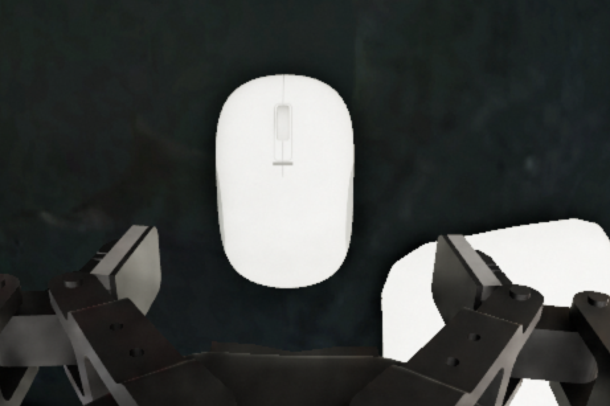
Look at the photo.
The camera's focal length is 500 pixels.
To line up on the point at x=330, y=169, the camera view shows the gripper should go up.
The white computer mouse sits 5 centimeters from the gripper's fingertips.
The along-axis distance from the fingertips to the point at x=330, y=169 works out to 5 centimeters.
